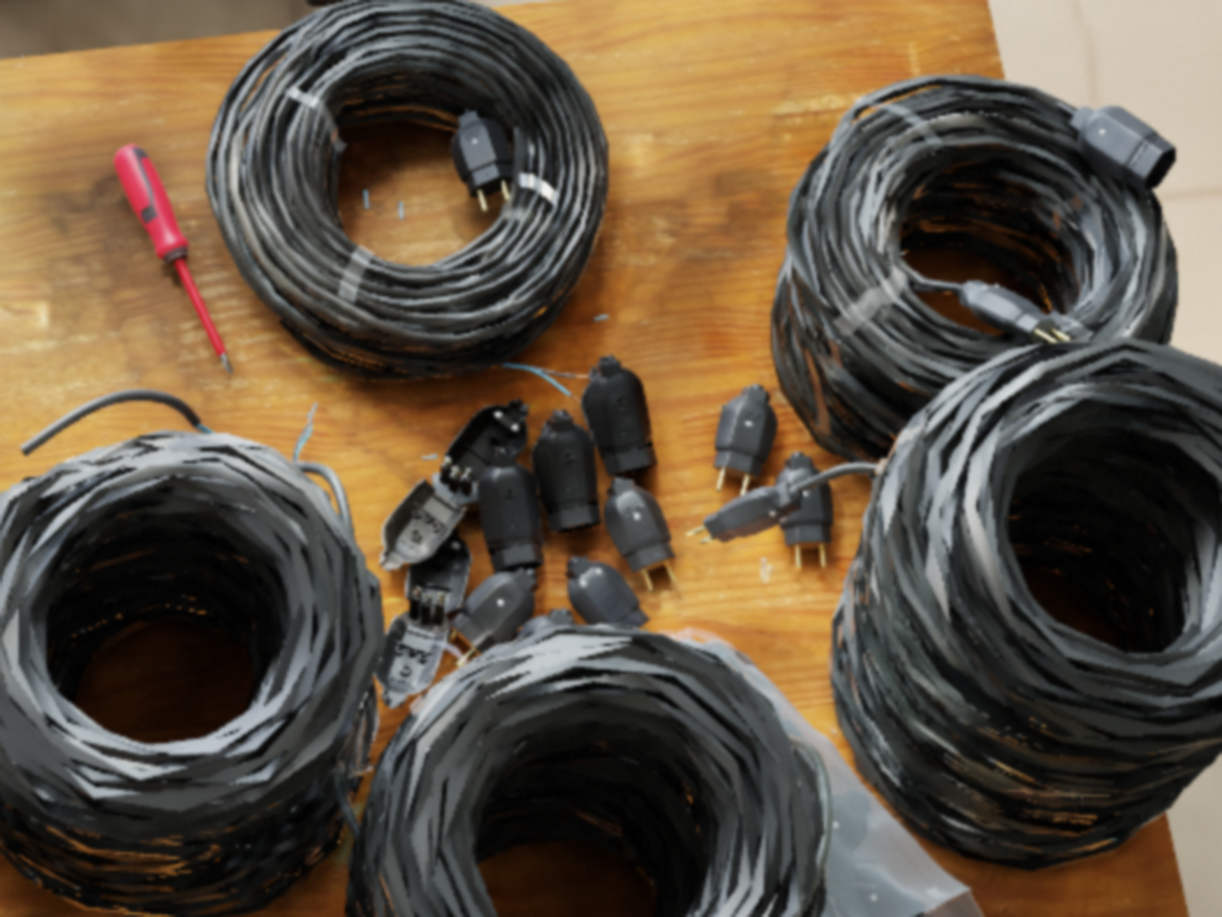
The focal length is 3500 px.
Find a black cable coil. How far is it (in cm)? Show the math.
Pixel: (484, 309)
Opposite edges: (243, 68), (575, 289)
Size in pixels = √((575 − 243)² + (289 − 68)²) = 399 px
Physical size ≈ 31.1 cm
Depth = focal length × physical size / size in pixels = 3500 × 31.1 / 399 = 272.8 cm
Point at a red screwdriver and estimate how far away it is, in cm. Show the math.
Pixel: (151, 218)
Opposite edges: (122, 146), (228, 358)
Size in pixels = √((228 − 122)² + (358 − 146)²) = 237 px
Physical size ≈ 18.7 cm
Depth = focal length × physical size / size in pixels = 3500 × 18.7 / 237 = 276.2 cm
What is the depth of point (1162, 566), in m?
2.479
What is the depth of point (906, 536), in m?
2.345
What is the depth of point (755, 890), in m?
2.239
